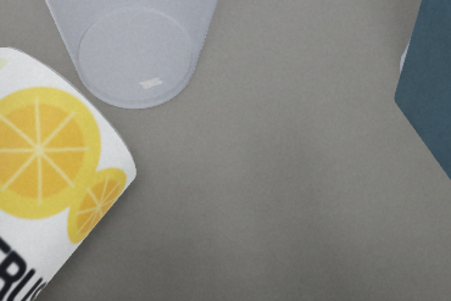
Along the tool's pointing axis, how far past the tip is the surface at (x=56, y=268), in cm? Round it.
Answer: 4 cm.
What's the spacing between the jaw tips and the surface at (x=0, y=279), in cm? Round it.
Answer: Something like 9 cm.
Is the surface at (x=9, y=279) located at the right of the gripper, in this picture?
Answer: No.
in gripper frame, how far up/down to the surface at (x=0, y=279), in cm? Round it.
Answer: The gripper should go 8 cm down.
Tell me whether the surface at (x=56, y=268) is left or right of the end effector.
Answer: My answer: left.
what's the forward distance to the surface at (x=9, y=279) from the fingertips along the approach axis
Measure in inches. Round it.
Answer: Around 1 in to go.
